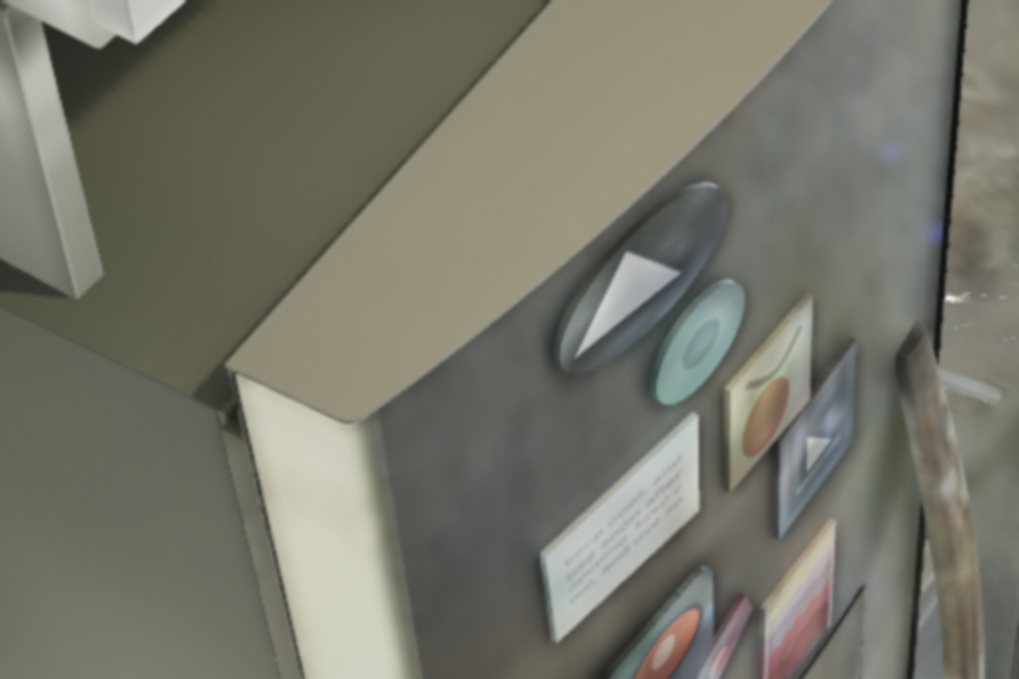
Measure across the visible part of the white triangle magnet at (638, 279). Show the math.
True size: about 9.4 cm
Edges: (562, 367), (719, 188)
Apparent size = sqrt((719 - 562)^2 + (367 - 188)^2) = 238 px
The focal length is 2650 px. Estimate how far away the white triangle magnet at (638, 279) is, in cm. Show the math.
Distance = focal length * true size / apparent size = 2650 * 9.4 / 238 = 104.7 cm
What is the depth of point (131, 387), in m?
1.001
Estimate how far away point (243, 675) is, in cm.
113.1
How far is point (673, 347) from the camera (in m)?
1.039
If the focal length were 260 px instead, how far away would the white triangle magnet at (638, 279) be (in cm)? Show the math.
Distance = focal length * true size / apparent size = 260 * 9.4 / 238 = 10.3 cm
